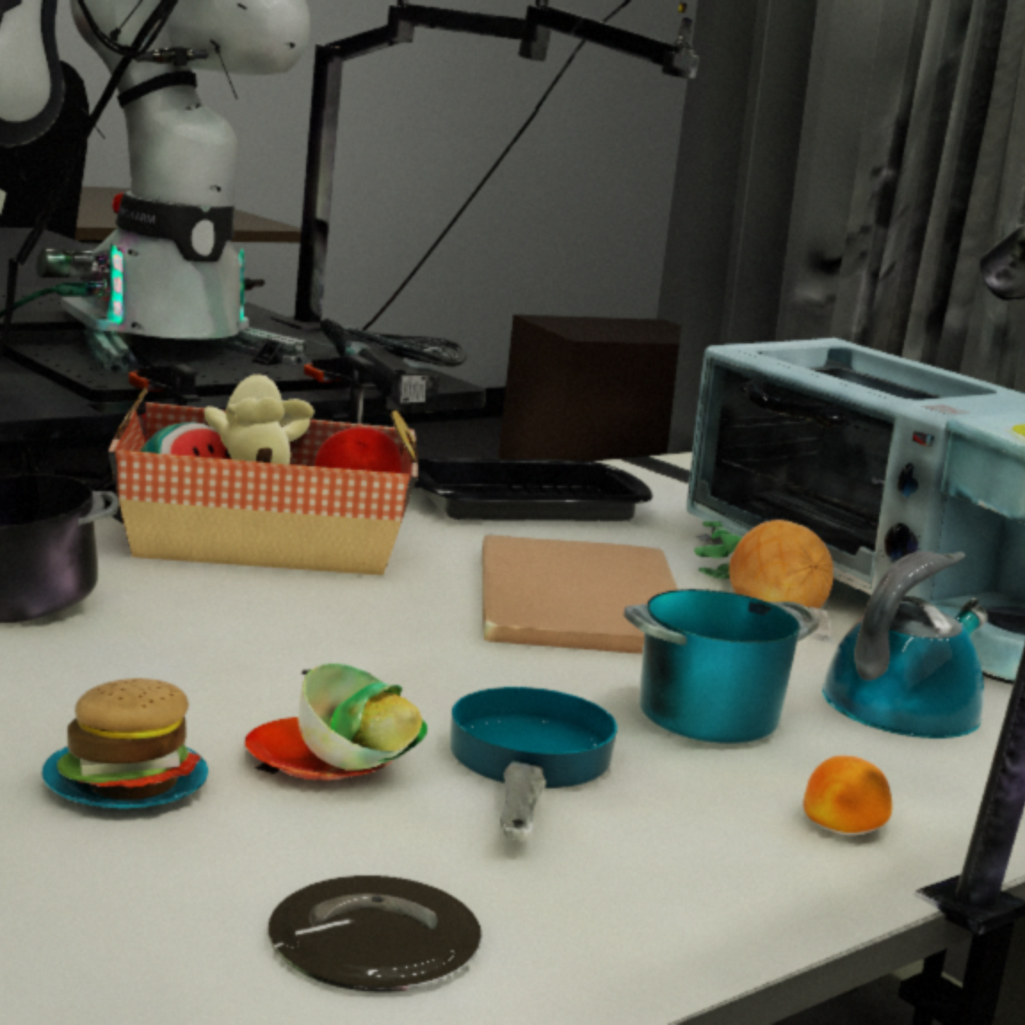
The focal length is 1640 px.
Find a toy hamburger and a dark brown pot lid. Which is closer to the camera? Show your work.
Toy hamburger: at (116, 746), depth ≈ 96.8 cm
Dark brown pot lid: at (369, 929), depth ≈ 86.5 cm
Comparison: 86.5 < 96.8
Answer: dark brown pot lid
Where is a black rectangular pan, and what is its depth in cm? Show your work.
Location: (467, 490)
Edges: (422, 488), (651, 492)
Span in pixels = √((651 - 422)² + (492 - 488)²) = 229 px
Actual span ≈ 24.5 cm
Distance = focal length × actual span / span in pixels = 1640 × 24.5 / 229 = 175.5 cm
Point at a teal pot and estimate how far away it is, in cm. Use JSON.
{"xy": [714, 694], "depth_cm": 116.8}
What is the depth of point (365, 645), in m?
1.295
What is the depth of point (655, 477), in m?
1.923
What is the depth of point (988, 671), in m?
1.379
